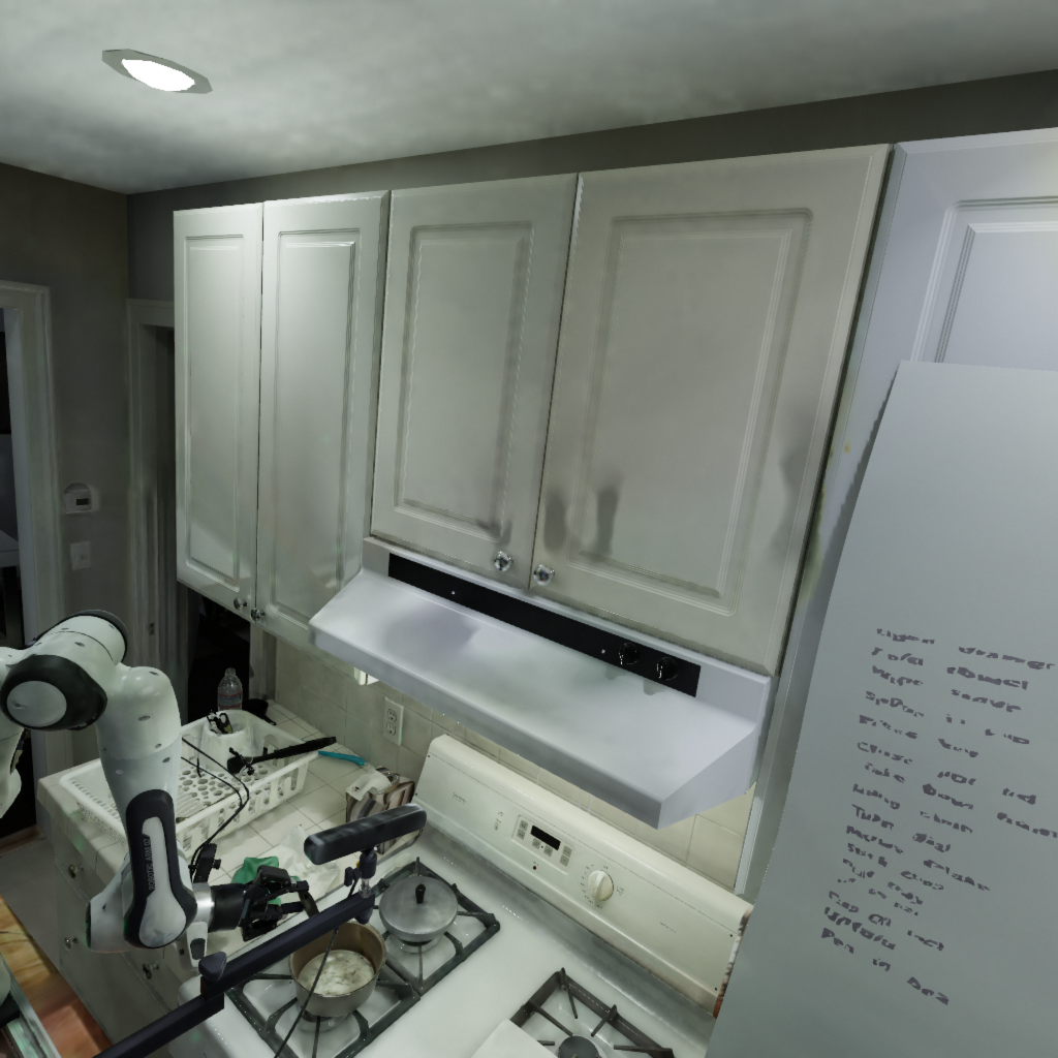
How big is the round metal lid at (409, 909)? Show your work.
Actual size: about 15.6 cm
Endpoints: (378, 909), (457, 909)
Apparent size = 457 - 378 = 79 px
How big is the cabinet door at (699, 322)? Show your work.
Actual size: about 59.0 cm
Endpoints: (634, 626), (735, 158)
Apparent size = sqrt((735 - 634)^2 + (626 - 158)^2) = 479 px
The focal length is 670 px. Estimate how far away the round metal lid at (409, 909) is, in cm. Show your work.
Distance from the camera = focal length * actual size / apparent size = 670 * 15.6 / 79 = 132.3 cm
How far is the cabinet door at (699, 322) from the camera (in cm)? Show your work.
Distance from the camera = focal length * actual size / apparent size = 670 * 59.0 / 479 = 82.5 cm
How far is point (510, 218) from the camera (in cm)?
97.3
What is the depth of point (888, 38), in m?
0.80
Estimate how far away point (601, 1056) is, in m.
1.15
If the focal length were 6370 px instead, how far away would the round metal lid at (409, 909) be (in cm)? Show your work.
Distance from the camera = focal length * actual size / apparent size = 6370 * 15.6 / 79 = 1257.9 cm
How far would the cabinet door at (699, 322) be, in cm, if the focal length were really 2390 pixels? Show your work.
Distance from the camera = focal length * actual size / apparent size = 2390 * 59.0 / 479 = 294.4 cm
